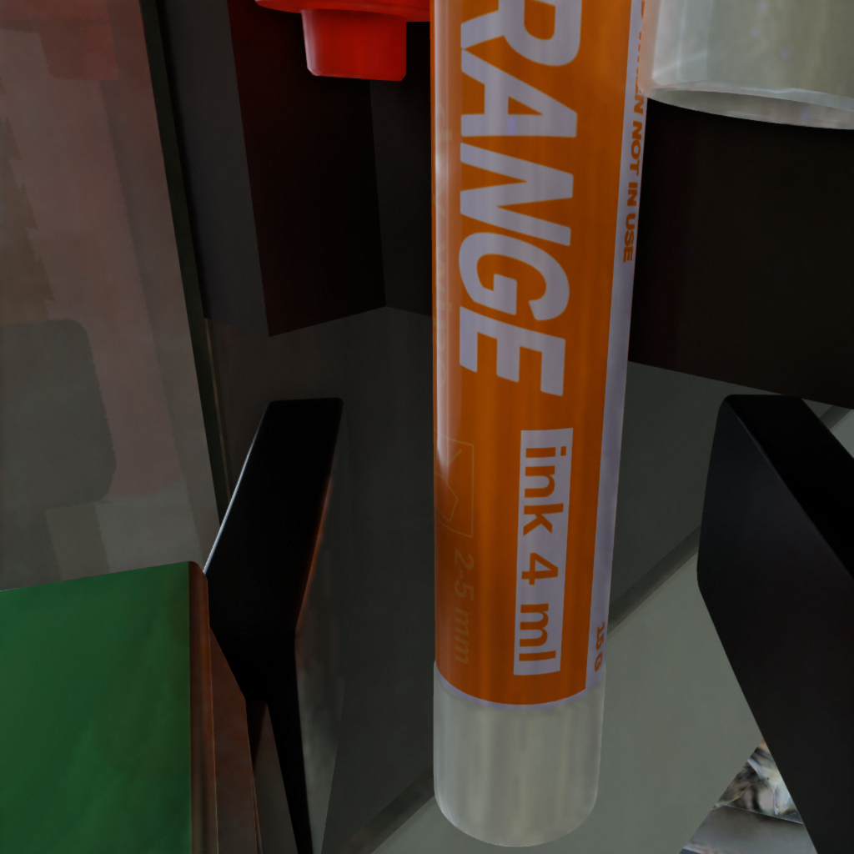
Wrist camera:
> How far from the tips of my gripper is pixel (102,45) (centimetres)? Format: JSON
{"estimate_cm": 5.7}
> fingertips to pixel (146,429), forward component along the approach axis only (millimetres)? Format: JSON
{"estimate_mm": 9}
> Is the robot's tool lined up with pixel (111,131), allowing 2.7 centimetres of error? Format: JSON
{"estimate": false}
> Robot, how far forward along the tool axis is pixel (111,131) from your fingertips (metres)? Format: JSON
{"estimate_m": 0.012}
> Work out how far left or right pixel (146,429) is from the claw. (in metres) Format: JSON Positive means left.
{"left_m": 0.040}
